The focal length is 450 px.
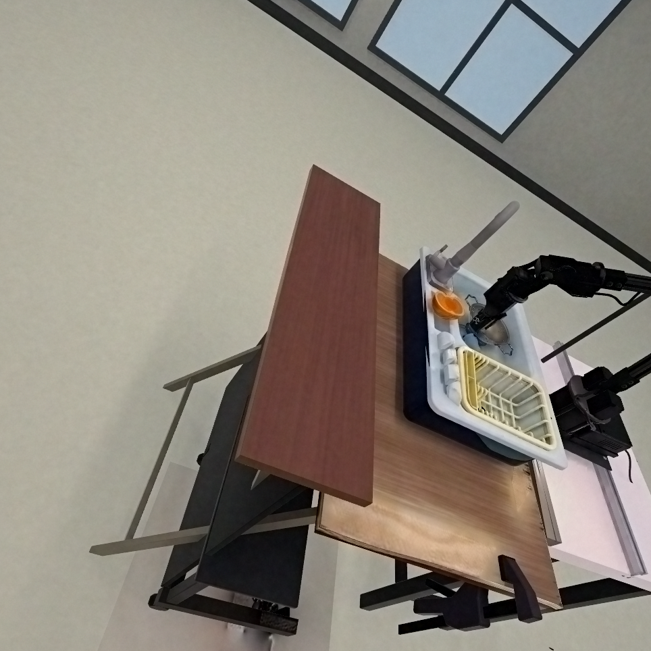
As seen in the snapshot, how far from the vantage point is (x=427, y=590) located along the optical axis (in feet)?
3.544

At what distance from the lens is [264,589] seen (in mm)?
822

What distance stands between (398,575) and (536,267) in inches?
35.37

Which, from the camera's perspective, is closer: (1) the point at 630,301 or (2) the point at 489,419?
(2) the point at 489,419

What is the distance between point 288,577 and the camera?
85.5 centimetres

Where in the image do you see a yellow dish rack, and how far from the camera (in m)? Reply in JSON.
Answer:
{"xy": [474, 398], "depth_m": 0.686}

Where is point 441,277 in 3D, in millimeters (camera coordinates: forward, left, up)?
(817, -211, 87)

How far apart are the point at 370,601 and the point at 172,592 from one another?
0.568m

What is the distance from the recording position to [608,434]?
2.998ft

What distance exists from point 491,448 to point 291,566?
0.451m

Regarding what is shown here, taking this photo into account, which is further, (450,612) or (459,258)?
(459,258)

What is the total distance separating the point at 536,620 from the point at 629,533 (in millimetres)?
433

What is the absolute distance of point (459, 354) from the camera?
0.729 meters

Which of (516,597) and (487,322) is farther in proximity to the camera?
(487,322)

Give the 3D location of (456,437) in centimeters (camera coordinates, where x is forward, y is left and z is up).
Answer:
(70.8, -20.7, -17.6)

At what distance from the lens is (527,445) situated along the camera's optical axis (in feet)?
2.245

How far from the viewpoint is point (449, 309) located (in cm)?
75.0

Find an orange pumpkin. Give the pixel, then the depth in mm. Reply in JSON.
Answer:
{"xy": [454, 305], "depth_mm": 765}

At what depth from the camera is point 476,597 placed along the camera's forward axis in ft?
2.123
